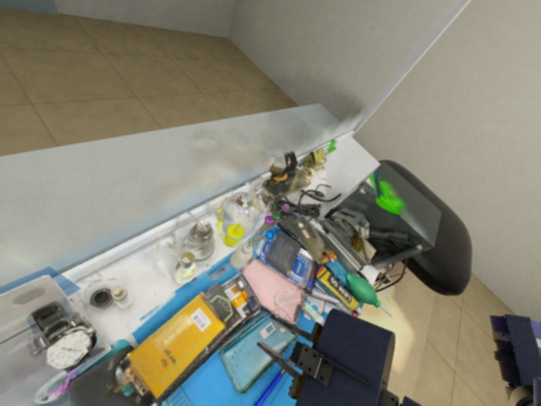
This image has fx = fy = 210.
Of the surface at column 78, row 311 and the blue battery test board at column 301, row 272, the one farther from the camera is the blue battery test board at column 301, row 272.
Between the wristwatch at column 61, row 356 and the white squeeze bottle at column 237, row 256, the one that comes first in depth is the wristwatch.
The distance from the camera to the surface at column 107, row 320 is 336 millimeters.
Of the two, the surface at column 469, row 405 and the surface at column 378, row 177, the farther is the surface at column 469, row 405.
